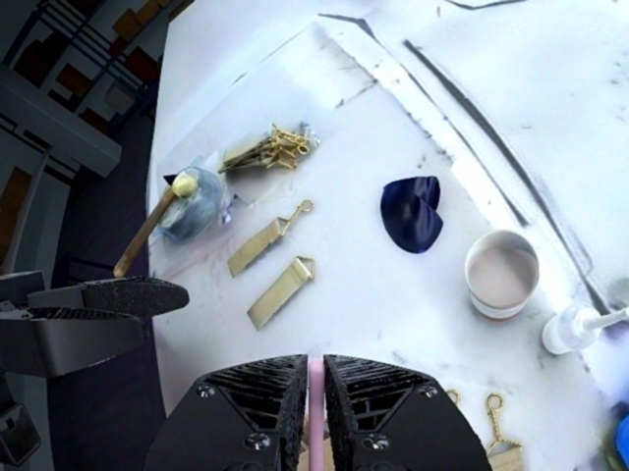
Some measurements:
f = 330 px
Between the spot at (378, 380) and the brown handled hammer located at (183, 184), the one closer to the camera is the spot at (378, 380).
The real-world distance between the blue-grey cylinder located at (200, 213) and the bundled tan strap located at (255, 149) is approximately 5.6 in.
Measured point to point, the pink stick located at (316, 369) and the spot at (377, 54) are 22.2 in apart.
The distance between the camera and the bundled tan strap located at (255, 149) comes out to 19.6 in.
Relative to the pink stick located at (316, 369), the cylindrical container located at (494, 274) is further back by 5.8 in.
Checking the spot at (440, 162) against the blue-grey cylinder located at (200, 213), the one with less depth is the spot at (440, 162).
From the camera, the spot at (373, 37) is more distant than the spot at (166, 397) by 3.6 in.
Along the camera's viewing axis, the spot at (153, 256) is 23.9 in out.
